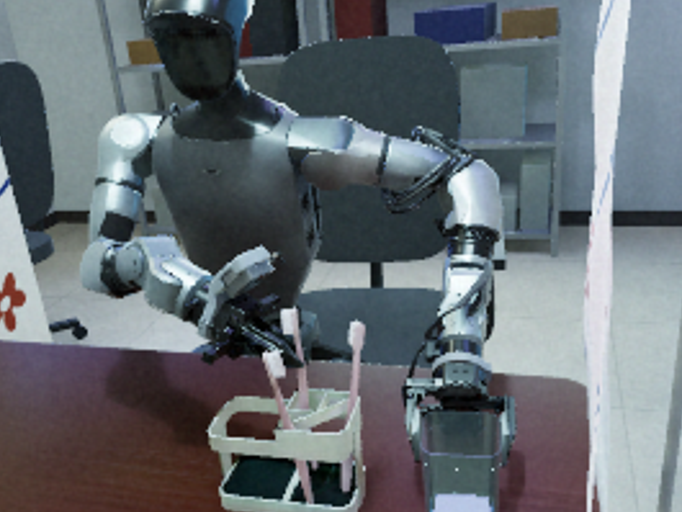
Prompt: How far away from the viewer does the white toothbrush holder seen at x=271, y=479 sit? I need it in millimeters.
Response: 788

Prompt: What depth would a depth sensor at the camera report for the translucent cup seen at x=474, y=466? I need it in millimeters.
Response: 665

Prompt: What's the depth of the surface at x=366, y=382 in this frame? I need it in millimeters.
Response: 995

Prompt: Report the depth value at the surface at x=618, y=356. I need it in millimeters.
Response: 2471

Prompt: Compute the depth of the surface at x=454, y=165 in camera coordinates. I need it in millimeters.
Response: 912

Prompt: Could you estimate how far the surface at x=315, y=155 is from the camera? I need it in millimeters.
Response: 909

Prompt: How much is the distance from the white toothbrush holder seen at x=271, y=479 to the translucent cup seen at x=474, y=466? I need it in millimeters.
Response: 242

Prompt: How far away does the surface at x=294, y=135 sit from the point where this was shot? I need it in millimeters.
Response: 924

